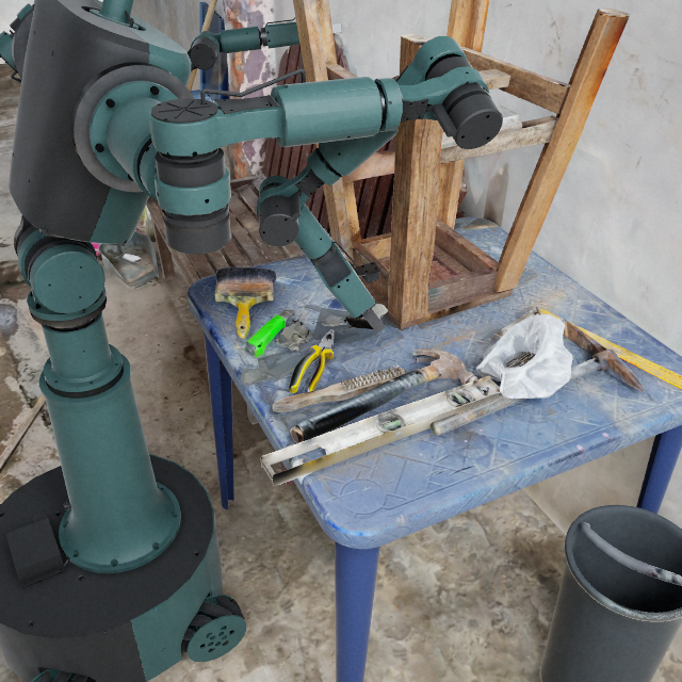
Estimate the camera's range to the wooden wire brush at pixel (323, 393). Maybe 1.30 meters.
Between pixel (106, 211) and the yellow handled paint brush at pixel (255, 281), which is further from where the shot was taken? The farther one is the yellow handled paint brush at pixel (255, 281).
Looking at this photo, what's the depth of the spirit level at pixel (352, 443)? Depth: 1.20 meters.
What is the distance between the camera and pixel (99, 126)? Close to 0.94 meters.
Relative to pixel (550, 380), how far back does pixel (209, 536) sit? Looks like 0.30 meters.
